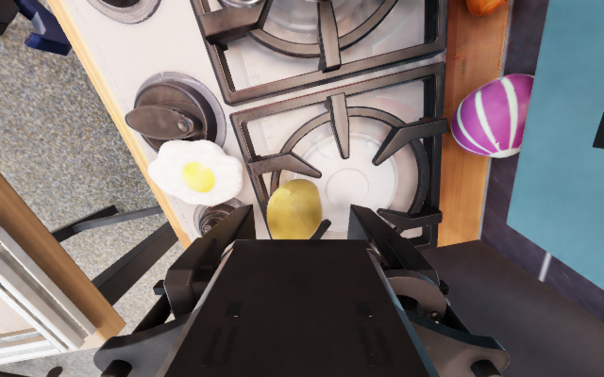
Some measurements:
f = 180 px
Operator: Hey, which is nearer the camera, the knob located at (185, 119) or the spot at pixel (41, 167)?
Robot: the knob located at (185, 119)
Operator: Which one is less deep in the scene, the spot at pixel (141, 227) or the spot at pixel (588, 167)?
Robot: the spot at pixel (588, 167)
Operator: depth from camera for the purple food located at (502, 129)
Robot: 102 mm
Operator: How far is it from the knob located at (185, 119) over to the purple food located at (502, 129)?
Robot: 177 mm
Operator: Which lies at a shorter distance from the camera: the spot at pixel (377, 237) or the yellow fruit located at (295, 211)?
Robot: the spot at pixel (377, 237)
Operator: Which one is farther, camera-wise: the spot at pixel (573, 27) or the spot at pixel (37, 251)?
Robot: the spot at pixel (37, 251)
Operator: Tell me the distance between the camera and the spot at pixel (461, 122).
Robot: 118 mm
